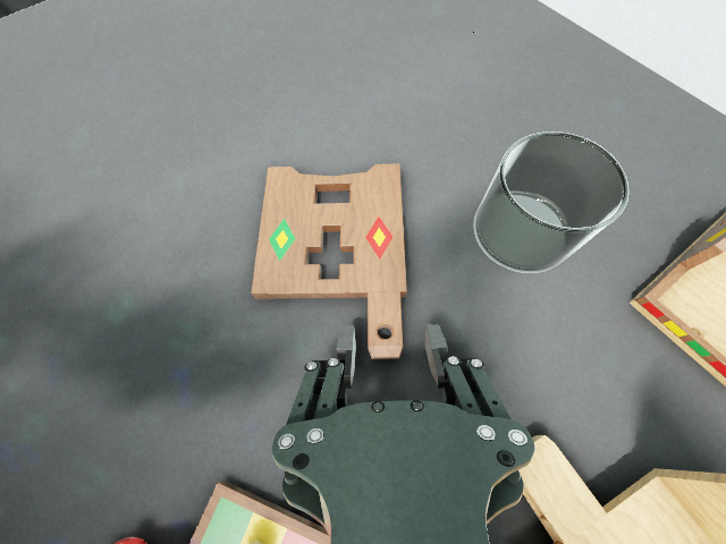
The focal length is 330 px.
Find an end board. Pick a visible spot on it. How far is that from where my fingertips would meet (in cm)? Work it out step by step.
Where the fingertips would meet: pixel (390, 339), depth: about 18.3 cm
End board: pixel (286, 254), depth: about 21.4 cm
Ahead = object depth - fingertip depth = 21.4 - 18.3 = 3.1 cm
Right of the fingertips: about -6.5 cm
Down from the fingertips: about -4.9 cm
Total distance = sqrt(ahead^2 + right^2 + down^2) = sqrt(3.1^2 + (-6.5)^2 + (-4.9)^2) = 8.7 cm
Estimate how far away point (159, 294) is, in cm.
21.8
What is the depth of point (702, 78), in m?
0.272
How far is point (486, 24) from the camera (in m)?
0.312
